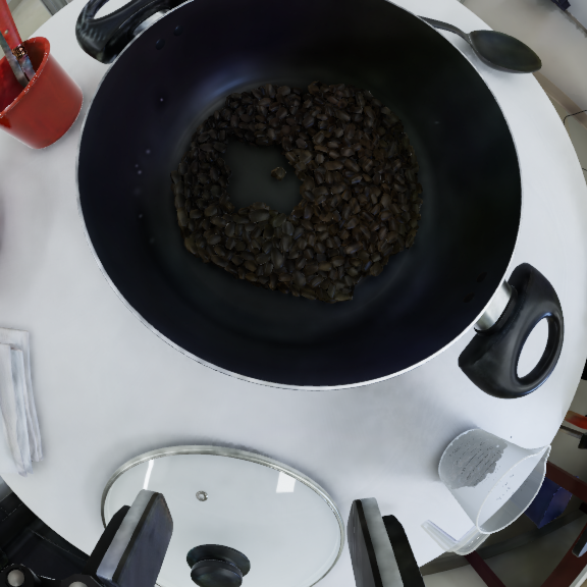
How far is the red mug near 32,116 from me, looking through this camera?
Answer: ~155 millimetres.
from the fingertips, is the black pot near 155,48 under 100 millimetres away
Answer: Nope.
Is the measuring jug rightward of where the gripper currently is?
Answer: Yep.
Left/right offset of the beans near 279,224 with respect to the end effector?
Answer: 4 millimetres right.
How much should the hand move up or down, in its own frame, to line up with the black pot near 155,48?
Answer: 206 millimetres up.
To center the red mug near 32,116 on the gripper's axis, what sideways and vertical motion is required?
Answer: 202 millimetres left / 198 millimetres up.
